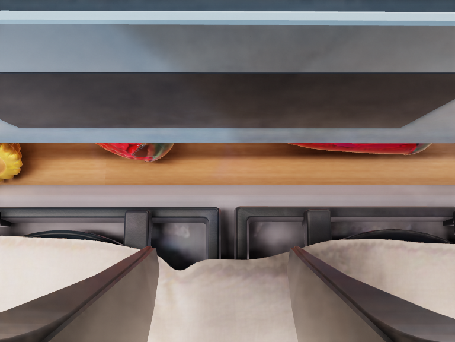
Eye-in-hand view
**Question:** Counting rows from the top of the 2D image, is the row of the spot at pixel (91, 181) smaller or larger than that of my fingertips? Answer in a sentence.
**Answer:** The row number is smaller for the spot at pixel (91, 181).

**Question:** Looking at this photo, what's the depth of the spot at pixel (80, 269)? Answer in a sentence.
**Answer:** The camera is separated from the spot at pixel (80, 269) by 0.168 meters.

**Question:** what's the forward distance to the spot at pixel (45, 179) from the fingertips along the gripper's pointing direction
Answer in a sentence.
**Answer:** In the gripper's forward direction, the gap from the tips to the spot at pixel (45, 179) measures 0.076 meters.

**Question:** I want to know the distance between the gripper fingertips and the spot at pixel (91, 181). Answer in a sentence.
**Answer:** The separation between the fingertips and the spot at pixel (91, 181) measures 0.108 meters.

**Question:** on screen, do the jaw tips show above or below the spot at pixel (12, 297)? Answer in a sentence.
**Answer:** The jaw tips appear above the spot at pixel (12, 297) in the shot.

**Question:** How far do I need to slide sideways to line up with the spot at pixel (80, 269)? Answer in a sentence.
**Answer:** In the left-right direction, the spot at pixel (80, 269) is displaced from the claw by 0.057 meters to the left.

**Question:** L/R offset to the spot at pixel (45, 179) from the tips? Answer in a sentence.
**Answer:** Compared with the fingertips, the spot at pixel (45, 179) sits off to the side by 0.090 meters to the left.

